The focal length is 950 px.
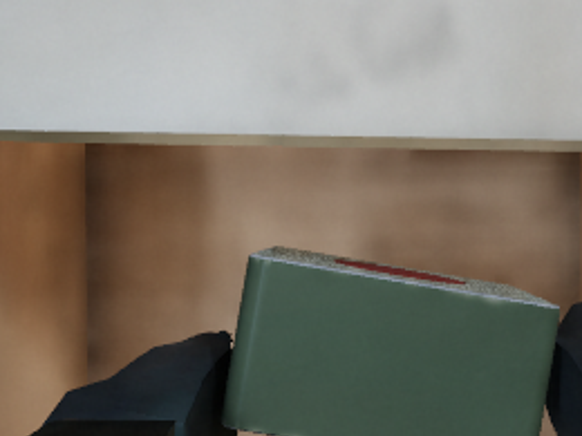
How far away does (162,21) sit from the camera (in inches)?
4.01

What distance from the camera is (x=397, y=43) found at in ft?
0.33

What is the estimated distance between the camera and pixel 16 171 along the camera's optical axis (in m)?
0.16

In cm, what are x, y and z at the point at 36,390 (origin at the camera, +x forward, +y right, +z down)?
(16.7, -4.3, 2.9)

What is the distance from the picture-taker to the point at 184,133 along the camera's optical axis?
10.1 cm

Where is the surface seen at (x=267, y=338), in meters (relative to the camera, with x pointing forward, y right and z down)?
(0.112, -0.003, 0.014)

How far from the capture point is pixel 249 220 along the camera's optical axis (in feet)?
0.65

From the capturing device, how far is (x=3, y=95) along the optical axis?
0.10 meters

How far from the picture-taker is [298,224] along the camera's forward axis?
197 mm

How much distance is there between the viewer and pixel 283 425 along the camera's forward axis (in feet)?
0.37

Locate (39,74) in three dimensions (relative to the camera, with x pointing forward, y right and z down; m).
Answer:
(0.102, -0.026, -0.015)

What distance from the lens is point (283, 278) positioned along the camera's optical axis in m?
0.11
